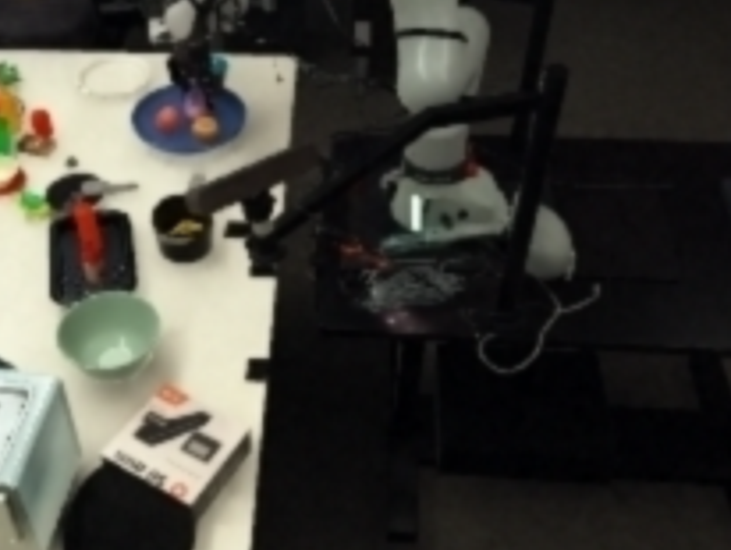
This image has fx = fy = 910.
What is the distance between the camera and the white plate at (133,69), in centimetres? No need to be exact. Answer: 211
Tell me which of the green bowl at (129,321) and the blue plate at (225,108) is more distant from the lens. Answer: blue plate
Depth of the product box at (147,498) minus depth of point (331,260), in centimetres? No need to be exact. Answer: -49
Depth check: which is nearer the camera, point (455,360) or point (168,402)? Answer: point (168,402)
